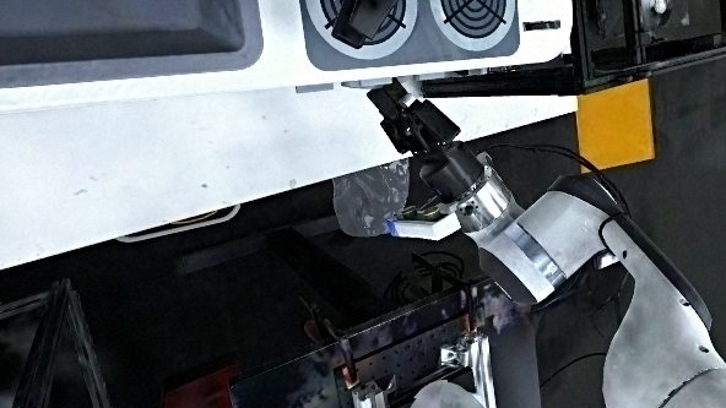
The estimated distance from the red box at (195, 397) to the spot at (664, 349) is 66 inches.
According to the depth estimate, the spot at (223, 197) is 39 inches from the camera.
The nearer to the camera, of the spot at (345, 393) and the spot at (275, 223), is the spot at (345, 393).
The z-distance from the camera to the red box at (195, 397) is 72 inches.
